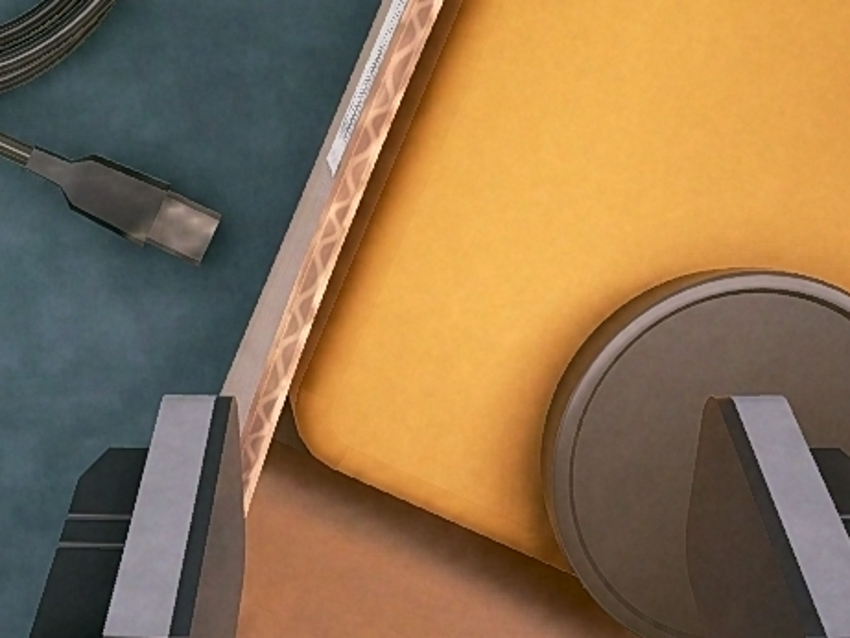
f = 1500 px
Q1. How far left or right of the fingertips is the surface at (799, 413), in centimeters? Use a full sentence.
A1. The sideways correction needed to align the end effector with the surface at (799, 413) is 7 centimeters to the right.

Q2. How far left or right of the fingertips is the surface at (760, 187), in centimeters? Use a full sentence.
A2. The sideways correction needed to align the end effector with the surface at (760, 187) is 6 centimeters to the right.

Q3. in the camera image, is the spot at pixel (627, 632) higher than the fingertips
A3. No.

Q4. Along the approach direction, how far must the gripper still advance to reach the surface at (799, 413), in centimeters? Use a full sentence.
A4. To be level with the surface at (799, 413), the gripper must still advance 10 centimeters.

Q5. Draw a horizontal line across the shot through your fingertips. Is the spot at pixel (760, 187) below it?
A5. No.

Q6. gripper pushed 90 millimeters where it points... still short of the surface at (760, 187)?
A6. yes

